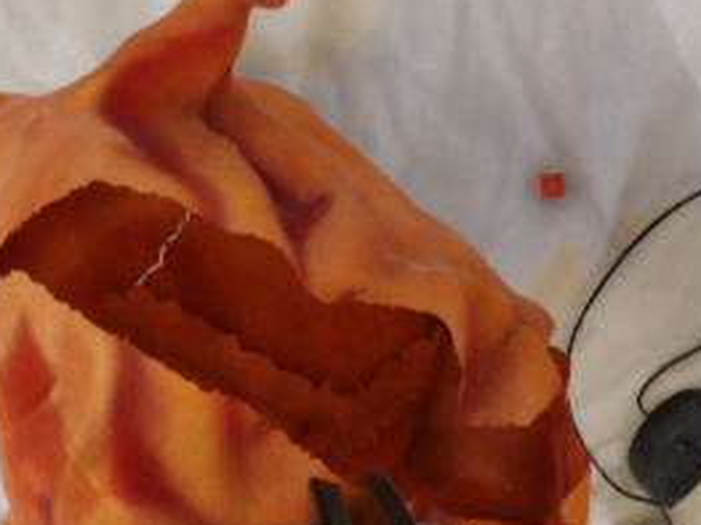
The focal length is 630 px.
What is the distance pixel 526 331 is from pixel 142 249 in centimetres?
18.0

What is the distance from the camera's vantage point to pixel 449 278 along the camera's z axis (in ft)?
0.668

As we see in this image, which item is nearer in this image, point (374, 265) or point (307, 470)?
point (307, 470)

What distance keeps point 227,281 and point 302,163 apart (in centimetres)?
8.9

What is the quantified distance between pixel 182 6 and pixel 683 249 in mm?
386

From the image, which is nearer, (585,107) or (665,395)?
(585,107)

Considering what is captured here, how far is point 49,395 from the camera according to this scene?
17.0cm

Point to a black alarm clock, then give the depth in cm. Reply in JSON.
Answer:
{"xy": [689, 427], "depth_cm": 43.0}

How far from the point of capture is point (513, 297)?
0.875 feet

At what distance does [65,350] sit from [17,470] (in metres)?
0.050

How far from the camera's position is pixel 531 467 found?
31.0 centimetres

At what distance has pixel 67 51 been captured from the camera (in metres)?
0.391

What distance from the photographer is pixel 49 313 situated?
0.550 ft

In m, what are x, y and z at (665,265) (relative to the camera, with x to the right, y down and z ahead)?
(0.239, -0.006, 0.439)

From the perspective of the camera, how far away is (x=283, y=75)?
394 mm

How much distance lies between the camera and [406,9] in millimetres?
401

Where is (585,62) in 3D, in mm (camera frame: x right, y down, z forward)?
(167, -143, 411)

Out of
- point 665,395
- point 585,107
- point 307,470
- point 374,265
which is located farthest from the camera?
point 665,395
